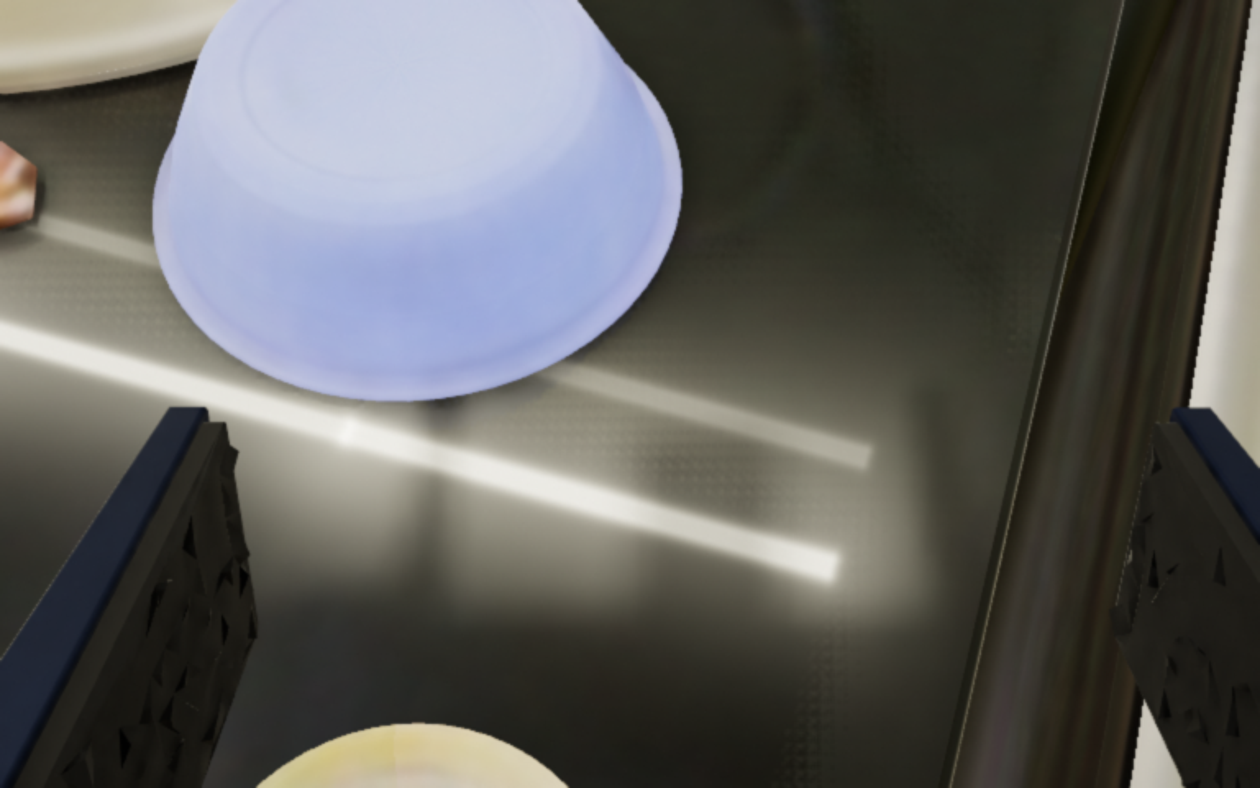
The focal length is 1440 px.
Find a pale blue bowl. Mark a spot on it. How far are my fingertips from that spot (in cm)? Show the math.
Where the fingertips would meet: at (687, 527), depth ≈ 14.3 cm
Pale blue bowl: at (534, 184), depth ≈ 28.1 cm
Ahead = object depth − fingertip depth = 28.1 − 14.3 = 13.8 cm
Right of the fingertips ≈ -2.4 cm
Down from the fingertips ≈ -5.4 cm
Distance = √(ahead² + right² + down²) = √(13.8² + (-2.4)² + (-5.4)²) = 15.0 cm
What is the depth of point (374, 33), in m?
0.302
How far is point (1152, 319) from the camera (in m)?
0.392
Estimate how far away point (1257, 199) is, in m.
0.338
